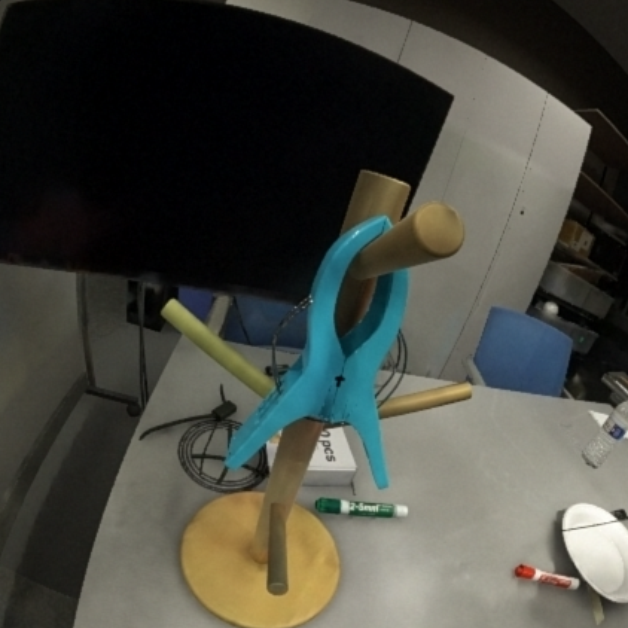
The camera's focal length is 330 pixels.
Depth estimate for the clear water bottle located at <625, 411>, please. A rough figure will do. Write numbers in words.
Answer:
forty-six centimetres
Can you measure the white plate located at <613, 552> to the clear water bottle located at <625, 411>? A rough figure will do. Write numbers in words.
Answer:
thirty-two centimetres
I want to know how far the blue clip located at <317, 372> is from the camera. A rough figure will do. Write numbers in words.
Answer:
twelve centimetres
